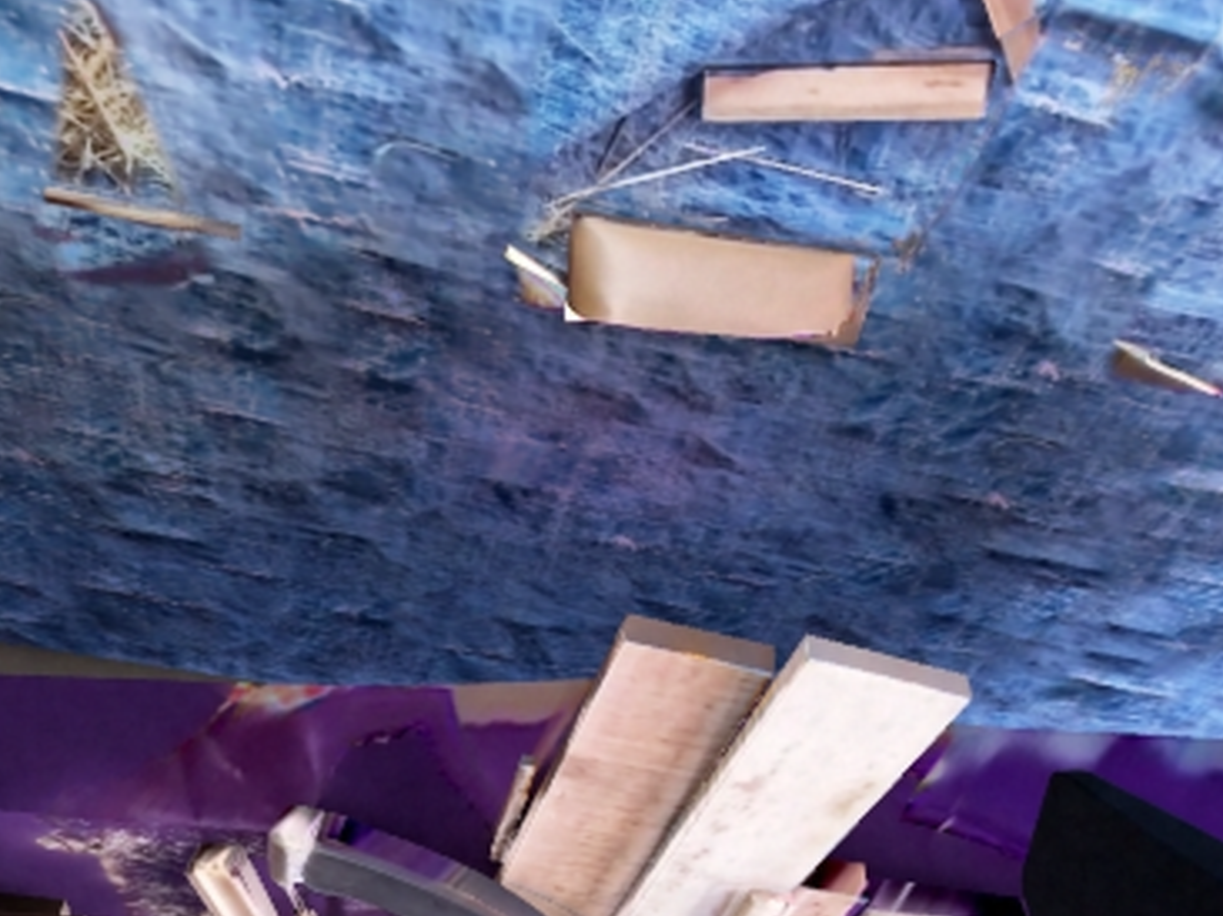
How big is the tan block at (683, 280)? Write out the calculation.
Real size ≈ 24.8 cm
Endpoints: (568, 264), (868, 307)
Size in the image = sqrt((868 - 568)^2 + (307 - 264)^2) = 303 px
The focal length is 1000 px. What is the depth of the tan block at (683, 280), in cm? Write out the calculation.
Distance from the camera = focal length * real size / size in the image = 1000 * 24.8 / 303 = 81.8 cm
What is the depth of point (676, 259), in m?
0.78
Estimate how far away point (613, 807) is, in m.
0.37
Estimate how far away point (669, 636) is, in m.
0.31
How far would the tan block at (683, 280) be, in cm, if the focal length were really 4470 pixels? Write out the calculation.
Distance from the camera = focal length * real size / size in the image = 4470 * 24.8 / 303 = 365.9 cm
